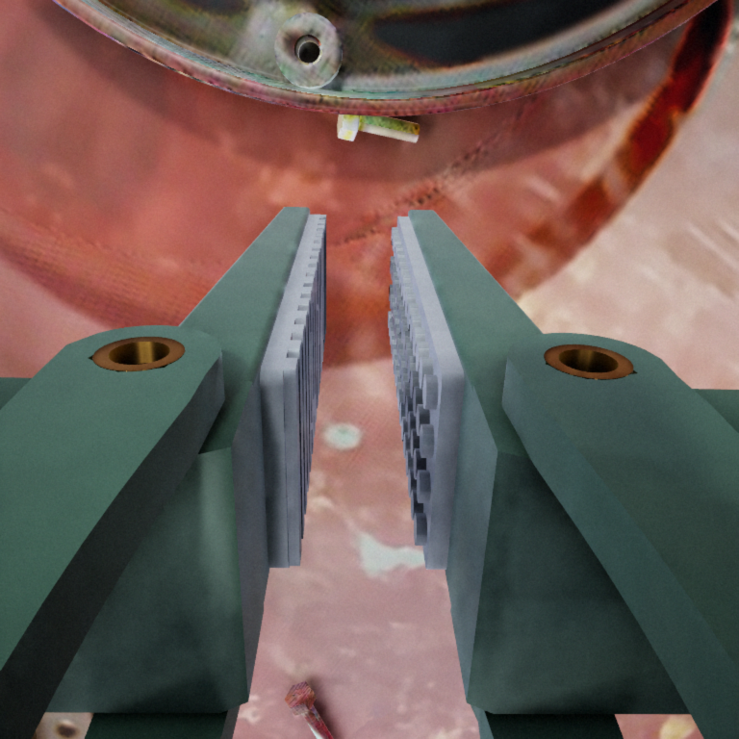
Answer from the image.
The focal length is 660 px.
Operator: Depth estimate for the spot at pixel (351, 0), please. Tell me briefly.
Robot: The camera is 119 mm from the spot at pixel (351, 0).
Operator: Can you tell me whether the spot at pixel (630, 314) or the bolt at (346, 125) is closer to the camera? Tell me briefly.
Robot: The closer one is the bolt at (346, 125).
Operator: What's nearer the camera in this picture, the spot at pixel (634, 560) or the spot at pixel (551, 148)? Tell me briefly.
Robot: The spot at pixel (634, 560) is closest.
Operator: If I'm looking through this camera, how far away is the spot at pixel (671, 345)? Tell me briefly.
Robot: That's 167 mm.
Operator: How far does the bolt at (346, 125) sit from the spot at pixel (634, 560)? Tell me briefly.
Robot: Straight line: 128 mm.
Operator: Depth comparison between the spot at pixel (340, 568) and the spot at pixel (686, 285): which is farther? Tell me briefly.
Robot: Probably the spot at pixel (340, 568).
